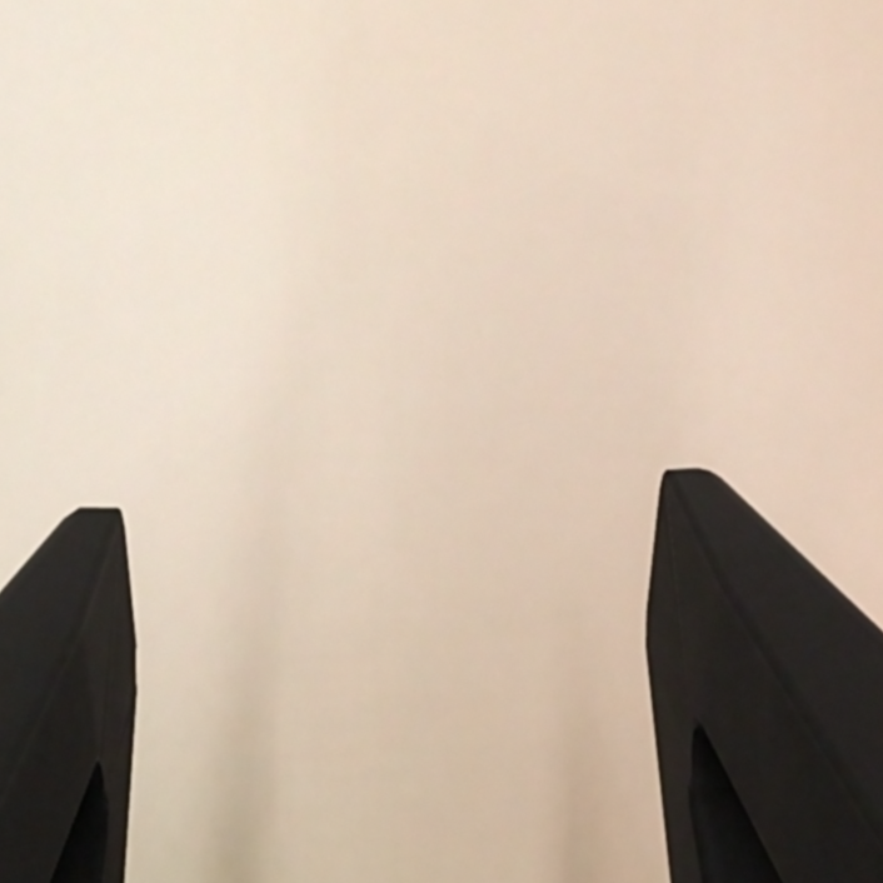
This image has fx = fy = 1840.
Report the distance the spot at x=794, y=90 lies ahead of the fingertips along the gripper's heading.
12.2 cm
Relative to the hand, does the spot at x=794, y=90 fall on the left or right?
right
